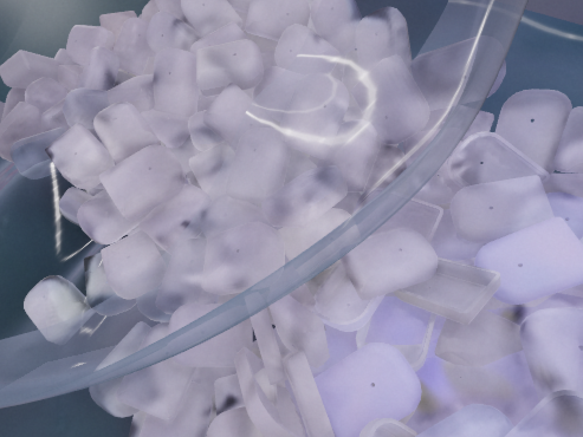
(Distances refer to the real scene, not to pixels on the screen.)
Let me check the distance from the point at (103, 195) to the point at (190, 4).
~11.3 cm
In this picture, how far from the camera is the point at (103, 195)?
~16.8 cm
How far is the point at (190, 4) from where the picture was taken?
~19.4 cm
Roughly how far is the point at (111, 406) from the point at (496, 148) in the actual scene?
~17.3 cm
Do you think the point at (496, 148) or the point at (494, 269) is closer to the camera?
the point at (494, 269)
